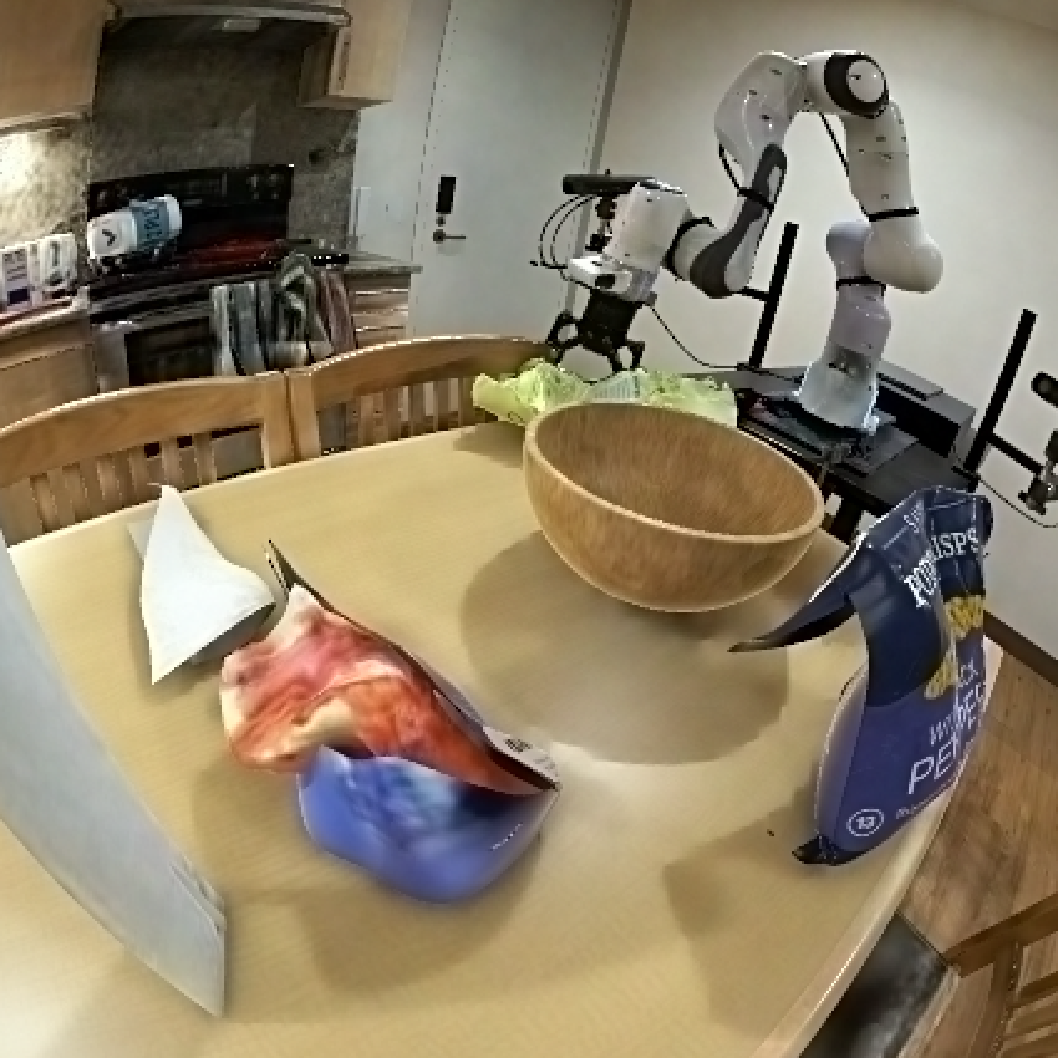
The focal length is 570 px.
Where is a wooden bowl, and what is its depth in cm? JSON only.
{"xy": [758, 511], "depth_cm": 57.5}
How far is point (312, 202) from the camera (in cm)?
173.9
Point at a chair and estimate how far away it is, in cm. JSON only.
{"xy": [384, 377], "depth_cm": 73.1}
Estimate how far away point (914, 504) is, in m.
0.319
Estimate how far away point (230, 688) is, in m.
0.286
